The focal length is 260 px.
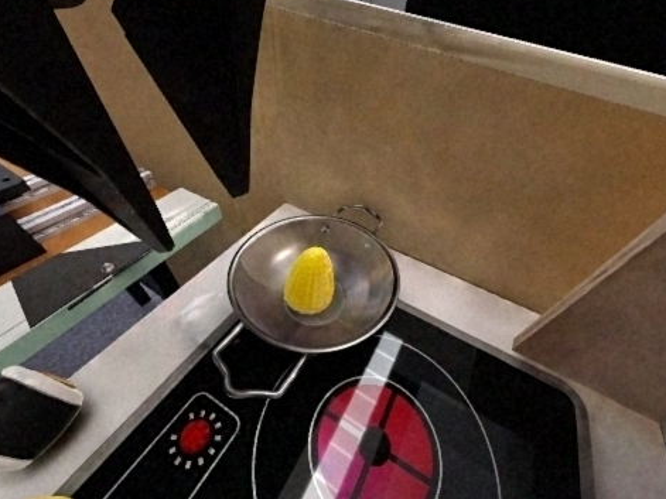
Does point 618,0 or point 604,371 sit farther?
point 618,0

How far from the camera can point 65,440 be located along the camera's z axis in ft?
0.38

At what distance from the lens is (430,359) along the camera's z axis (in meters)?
0.15

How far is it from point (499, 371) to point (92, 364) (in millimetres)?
220

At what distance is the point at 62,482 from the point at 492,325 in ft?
0.75

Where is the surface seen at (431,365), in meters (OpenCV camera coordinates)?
(0.055, 0.064, 0.147)

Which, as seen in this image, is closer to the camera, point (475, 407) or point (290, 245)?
point (475, 407)

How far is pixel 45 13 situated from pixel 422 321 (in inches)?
7.10

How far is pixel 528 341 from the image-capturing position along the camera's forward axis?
0.15 meters

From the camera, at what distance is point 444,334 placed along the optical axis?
160mm

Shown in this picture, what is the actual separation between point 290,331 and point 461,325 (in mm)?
108

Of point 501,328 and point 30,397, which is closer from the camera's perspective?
point 30,397

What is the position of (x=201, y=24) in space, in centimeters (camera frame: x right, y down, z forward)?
(-4.0, -6.8, 8.0)

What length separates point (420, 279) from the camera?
194 mm

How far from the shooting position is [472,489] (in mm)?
111

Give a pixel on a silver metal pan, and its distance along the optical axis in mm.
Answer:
(355, 249), 184 mm

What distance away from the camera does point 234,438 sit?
0.12 m

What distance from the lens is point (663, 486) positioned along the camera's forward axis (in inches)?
4.72
